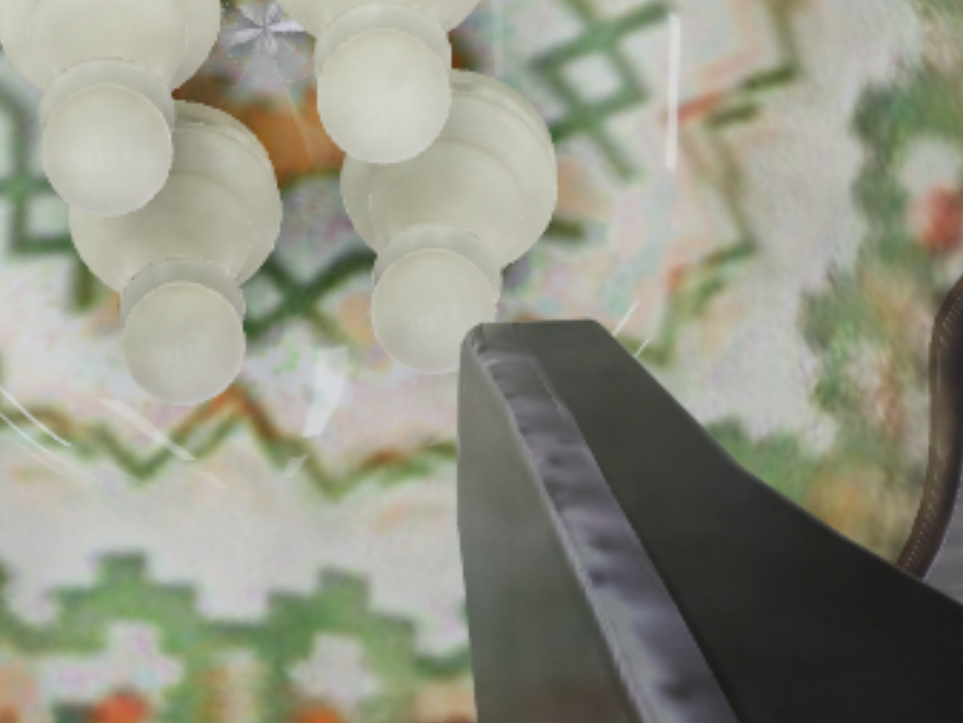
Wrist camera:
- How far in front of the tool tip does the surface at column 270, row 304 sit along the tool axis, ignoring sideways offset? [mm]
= 59
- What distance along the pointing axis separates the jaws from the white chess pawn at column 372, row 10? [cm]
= 2.9
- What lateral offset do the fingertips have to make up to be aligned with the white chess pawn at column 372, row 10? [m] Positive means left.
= -0.017
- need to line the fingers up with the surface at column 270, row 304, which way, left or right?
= right
